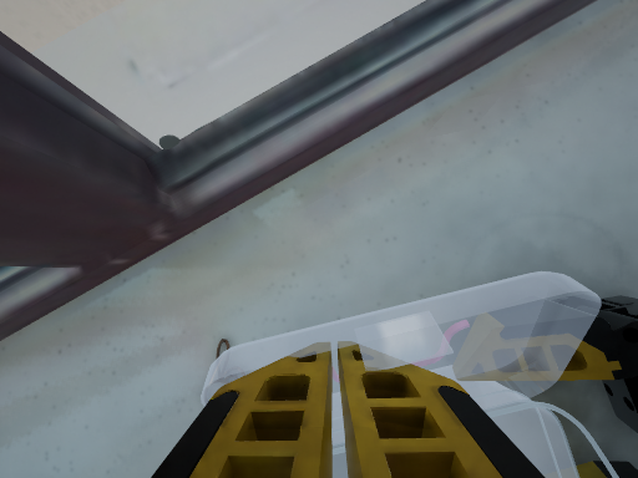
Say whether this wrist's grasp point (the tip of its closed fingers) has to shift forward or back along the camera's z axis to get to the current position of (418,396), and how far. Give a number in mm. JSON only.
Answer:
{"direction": "back", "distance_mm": 33}

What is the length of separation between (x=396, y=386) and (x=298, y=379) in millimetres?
25

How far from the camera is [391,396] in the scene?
0.226 feet

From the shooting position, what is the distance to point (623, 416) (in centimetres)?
14.6

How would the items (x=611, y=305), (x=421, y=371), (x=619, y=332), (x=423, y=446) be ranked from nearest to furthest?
(x=423, y=446) → (x=421, y=371) → (x=619, y=332) → (x=611, y=305)

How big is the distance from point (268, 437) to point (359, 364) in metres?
0.03

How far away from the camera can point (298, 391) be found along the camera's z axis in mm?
69

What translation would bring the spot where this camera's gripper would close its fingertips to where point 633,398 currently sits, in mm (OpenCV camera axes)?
(152, 41, 44)

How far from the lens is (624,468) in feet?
0.47

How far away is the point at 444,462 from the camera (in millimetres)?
43

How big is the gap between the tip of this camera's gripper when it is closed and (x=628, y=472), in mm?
185

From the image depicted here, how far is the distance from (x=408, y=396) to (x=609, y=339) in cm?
10.6

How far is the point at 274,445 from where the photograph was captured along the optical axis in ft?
0.15

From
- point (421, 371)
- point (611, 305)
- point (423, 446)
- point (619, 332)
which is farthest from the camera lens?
point (611, 305)

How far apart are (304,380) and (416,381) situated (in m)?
0.03

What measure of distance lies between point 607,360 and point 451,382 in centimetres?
10.0

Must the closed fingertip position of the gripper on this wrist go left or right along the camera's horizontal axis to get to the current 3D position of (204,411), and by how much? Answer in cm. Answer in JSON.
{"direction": "left", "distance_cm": 2.8}

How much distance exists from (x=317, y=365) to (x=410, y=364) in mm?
24

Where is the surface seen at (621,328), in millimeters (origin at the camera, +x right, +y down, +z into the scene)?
(121, 36, 108)

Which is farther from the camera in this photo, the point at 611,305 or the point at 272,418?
the point at 611,305

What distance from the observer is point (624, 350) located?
10.7cm

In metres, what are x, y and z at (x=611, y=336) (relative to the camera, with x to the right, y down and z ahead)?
(0.118, 0.039, 0.108)

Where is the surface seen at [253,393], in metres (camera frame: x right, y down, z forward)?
(-0.014, 0.034, 0.059)

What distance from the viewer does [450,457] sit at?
4.2 cm

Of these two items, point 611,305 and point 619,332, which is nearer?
point 619,332

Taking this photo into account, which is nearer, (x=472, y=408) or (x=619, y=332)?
(x=472, y=408)

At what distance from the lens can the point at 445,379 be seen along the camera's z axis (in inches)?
2.43
